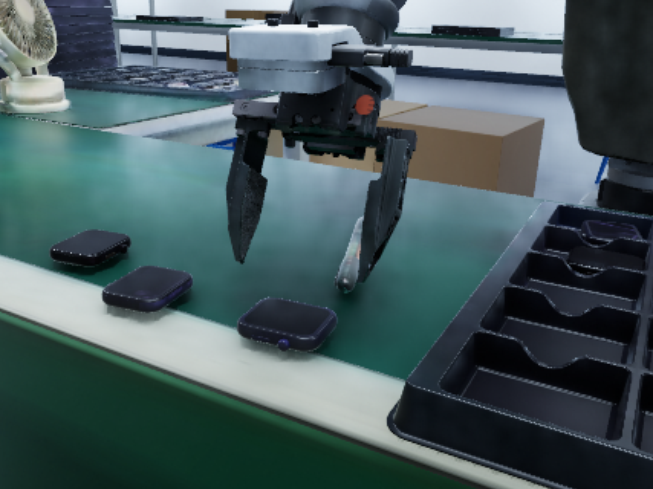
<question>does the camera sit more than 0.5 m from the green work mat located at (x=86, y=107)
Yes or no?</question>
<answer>Yes.</answer>
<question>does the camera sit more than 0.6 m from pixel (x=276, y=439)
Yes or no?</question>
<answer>No.</answer>
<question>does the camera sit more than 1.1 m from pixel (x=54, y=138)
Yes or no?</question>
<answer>No.</answer>
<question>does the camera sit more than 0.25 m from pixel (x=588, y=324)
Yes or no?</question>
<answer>Yes.</answer>
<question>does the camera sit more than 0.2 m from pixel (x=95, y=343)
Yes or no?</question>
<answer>Yes.</answer>
